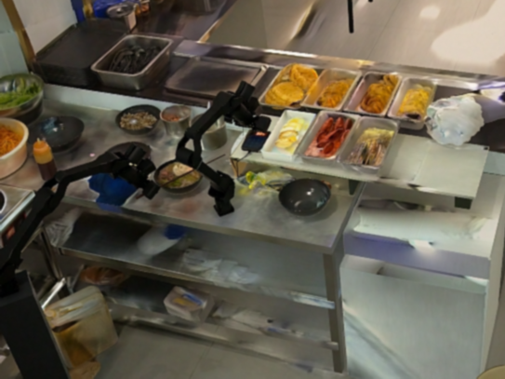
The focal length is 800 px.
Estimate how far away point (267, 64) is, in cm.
369.8
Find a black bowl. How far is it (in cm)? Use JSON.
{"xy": [315, 196], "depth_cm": 308.1}
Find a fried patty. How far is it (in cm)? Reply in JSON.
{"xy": [279, 93], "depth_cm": 340.6}
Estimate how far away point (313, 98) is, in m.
3.447
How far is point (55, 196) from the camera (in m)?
2.711
